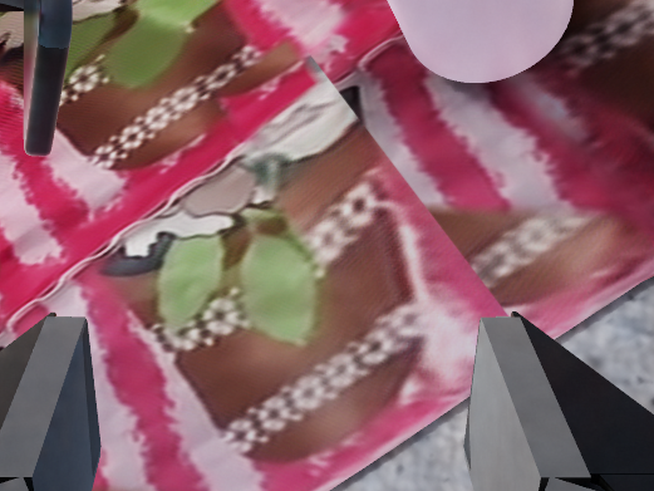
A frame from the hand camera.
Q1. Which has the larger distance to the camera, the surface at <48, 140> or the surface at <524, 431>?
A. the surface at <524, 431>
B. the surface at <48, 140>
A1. B

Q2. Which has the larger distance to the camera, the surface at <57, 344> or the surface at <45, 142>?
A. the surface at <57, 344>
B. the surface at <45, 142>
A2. B

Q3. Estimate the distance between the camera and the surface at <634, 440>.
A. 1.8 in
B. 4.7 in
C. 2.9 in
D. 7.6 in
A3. B

